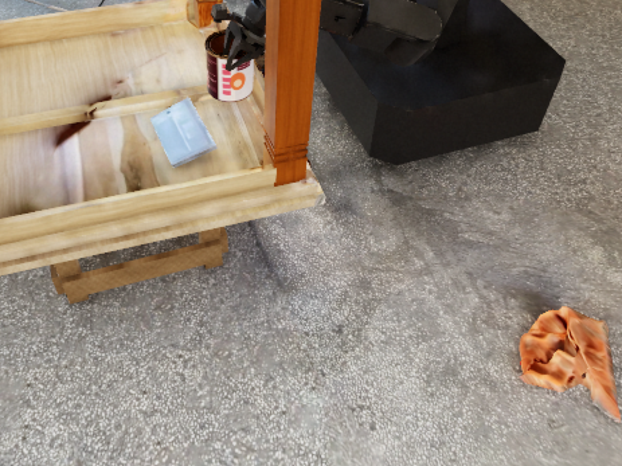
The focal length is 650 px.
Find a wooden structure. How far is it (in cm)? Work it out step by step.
Location: (214, 246)
Endpoints: (53, 285), (228, 247)
Size in pixels = √((228 - 53)² + (285 - 247)²) = 179 px
Actual size ≈ 44.7 cm
Depth = focal length · actual size / size in pixels = 650 · 44.7 / 179 = 162.3 cm
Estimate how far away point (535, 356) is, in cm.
152.3
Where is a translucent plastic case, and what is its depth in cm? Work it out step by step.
Location: (187, 134)
Endpoints: (161, 143), (202, 122)
Size in pixels = √((202 - 161)² + (143 - 122)²) = 46 px
Actual size ≈ 10.5 cm
Depth = focal length · actual size / size in pixels = 650 · 10.5 / 46 = 148.4 cm
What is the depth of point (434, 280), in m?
1.697
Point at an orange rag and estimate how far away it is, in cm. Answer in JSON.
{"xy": [548, 347], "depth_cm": 154.5}
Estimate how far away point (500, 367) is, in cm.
152.5
